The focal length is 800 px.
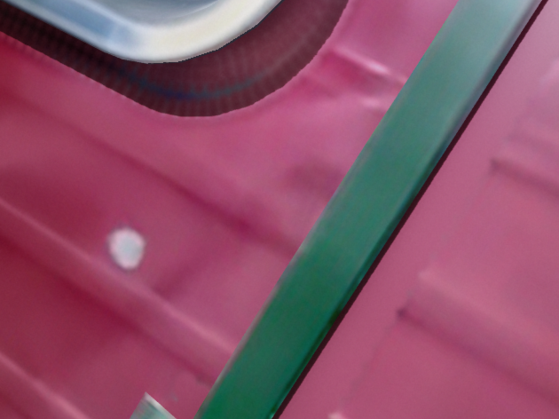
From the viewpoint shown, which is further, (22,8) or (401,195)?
(22,8)

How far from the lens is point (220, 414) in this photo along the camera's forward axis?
19.3cm

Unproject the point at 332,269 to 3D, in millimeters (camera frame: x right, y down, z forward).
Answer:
(12, 14, 184)

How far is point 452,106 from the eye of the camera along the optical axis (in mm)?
175

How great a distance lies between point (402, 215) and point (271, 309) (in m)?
0.039

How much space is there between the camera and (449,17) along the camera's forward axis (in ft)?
0.580

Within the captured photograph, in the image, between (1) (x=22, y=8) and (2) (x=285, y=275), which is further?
(1) (x=22, y=8)

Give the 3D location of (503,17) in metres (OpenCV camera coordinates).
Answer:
(0.049, -0.042, 0.172)

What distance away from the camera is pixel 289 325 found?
0.187 meters

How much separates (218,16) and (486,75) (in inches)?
2.43

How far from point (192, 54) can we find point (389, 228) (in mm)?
61

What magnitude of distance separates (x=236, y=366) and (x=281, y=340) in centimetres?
1.4

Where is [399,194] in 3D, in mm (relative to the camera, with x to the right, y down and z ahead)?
(27, -3, 178)

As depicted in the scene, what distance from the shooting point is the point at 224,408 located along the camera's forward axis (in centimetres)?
19.3

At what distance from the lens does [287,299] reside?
0.188 metres

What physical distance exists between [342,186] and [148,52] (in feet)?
0.184

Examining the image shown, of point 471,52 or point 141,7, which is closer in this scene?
point 471,52

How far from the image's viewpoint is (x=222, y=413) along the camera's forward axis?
0.193 metres

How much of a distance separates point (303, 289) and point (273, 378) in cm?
2.2

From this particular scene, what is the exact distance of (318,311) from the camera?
0.604ft

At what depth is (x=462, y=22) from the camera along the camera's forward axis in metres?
0.176
